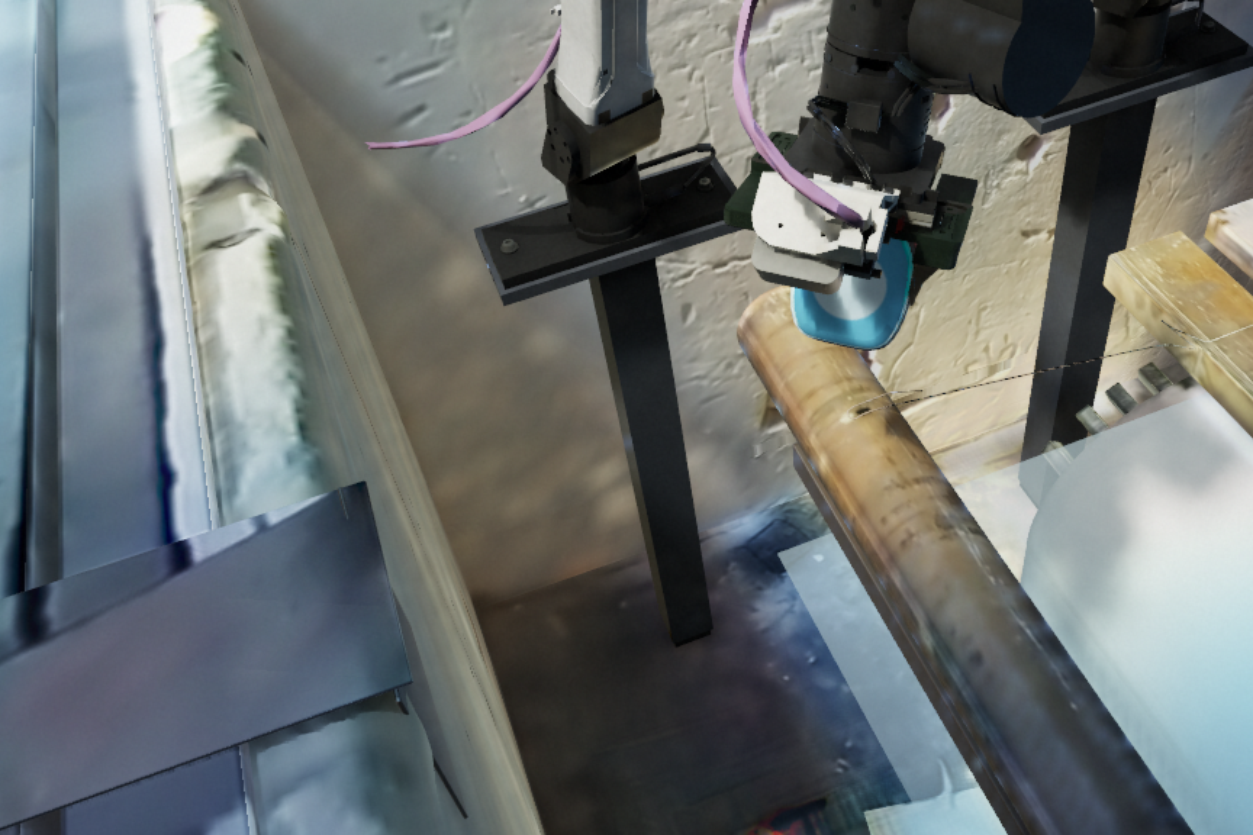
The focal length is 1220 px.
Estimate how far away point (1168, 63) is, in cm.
109.9
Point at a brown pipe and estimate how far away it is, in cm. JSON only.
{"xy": [979, 661], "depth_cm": 73.1}
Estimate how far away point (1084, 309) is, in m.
1.313
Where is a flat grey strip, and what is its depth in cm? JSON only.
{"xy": [219, 673], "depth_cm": 44.1}
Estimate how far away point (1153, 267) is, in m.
1.037
